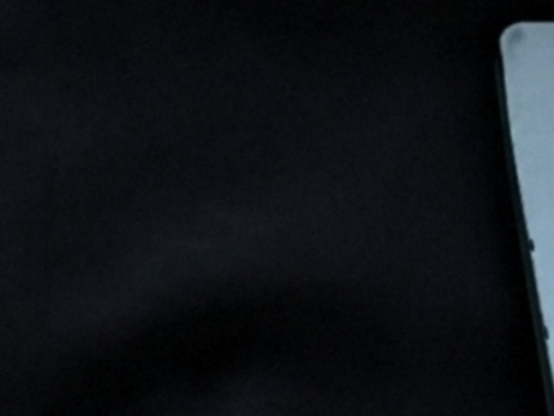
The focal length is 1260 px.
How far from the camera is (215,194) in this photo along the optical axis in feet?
0.775

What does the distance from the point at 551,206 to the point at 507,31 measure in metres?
0.040

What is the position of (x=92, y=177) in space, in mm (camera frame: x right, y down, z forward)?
(-33, -6, 225)

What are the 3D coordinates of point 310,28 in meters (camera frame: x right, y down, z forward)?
(0.007, -0.036, 0.257)

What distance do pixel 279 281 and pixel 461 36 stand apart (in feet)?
0.244

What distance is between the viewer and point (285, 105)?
0.826ft

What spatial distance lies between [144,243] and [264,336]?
2.7 centimetres

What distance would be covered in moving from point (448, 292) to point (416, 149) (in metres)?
0.030

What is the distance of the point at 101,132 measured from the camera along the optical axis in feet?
0.761

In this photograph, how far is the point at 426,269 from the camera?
0.765 ft

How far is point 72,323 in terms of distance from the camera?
0.208 meters

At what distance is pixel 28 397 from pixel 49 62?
67 millimetres

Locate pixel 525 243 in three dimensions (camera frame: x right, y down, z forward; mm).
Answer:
(46, 7, 239)

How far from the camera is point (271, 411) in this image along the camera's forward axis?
0.724 ft

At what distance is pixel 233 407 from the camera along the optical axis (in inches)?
8.63

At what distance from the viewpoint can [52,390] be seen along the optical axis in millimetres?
205

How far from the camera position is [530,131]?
9.67 inches
